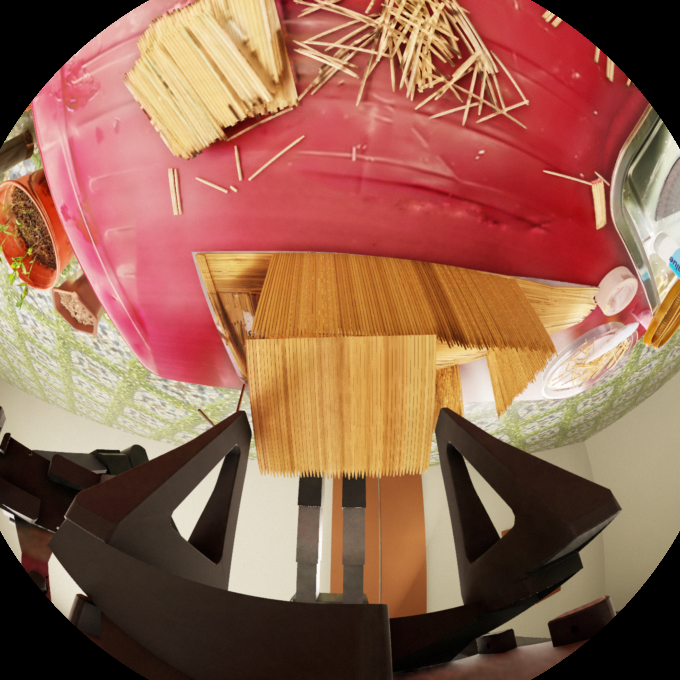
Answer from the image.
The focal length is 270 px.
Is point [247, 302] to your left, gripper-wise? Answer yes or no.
Yes.
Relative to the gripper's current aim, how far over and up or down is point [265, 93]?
Left 3.0 centimetres, up 13.2 centimetres.
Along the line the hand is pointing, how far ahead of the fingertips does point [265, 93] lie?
Roughly 2.5 centimetres.
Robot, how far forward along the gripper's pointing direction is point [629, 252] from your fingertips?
Roughly 3.7 centimetres.
